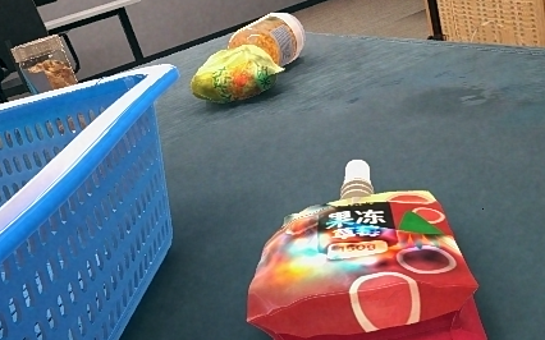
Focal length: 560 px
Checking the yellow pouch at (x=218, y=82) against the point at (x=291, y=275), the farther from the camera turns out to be the yellow pouch at (x=218, y=82).
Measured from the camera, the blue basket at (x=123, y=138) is 286 mm away.
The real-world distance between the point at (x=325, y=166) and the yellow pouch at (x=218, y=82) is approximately 248 mm.
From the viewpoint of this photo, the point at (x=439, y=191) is 325 mm away.
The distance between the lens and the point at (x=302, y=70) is 684 mm.
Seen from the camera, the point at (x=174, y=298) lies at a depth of 307 mm.
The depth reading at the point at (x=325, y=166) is 404 mm.
